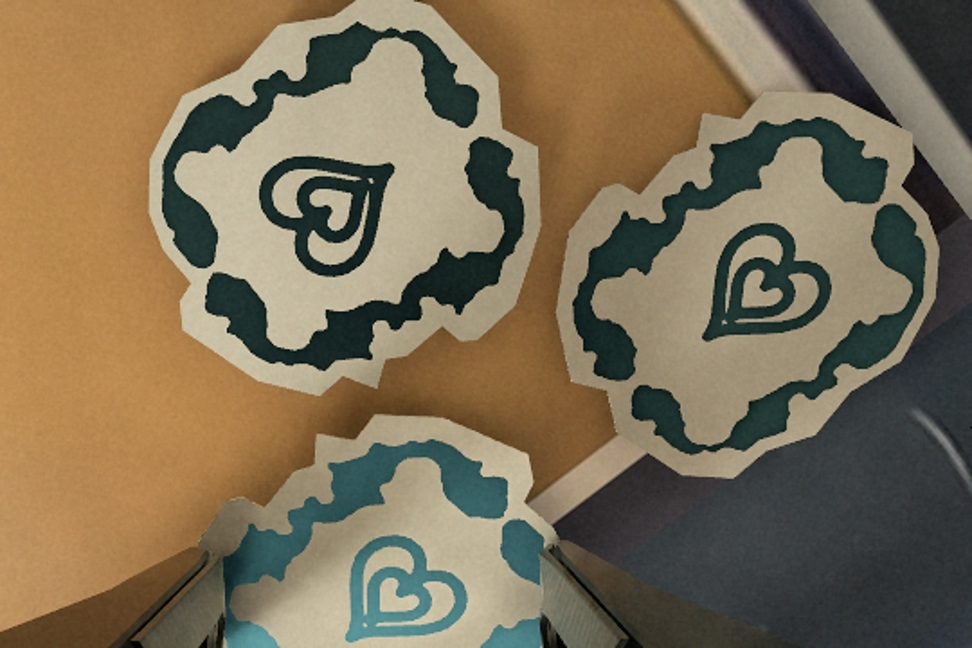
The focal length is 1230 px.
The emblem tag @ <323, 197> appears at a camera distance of 18 cm.
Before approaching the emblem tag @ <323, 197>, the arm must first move 1 cm to the left and 6 cm up.
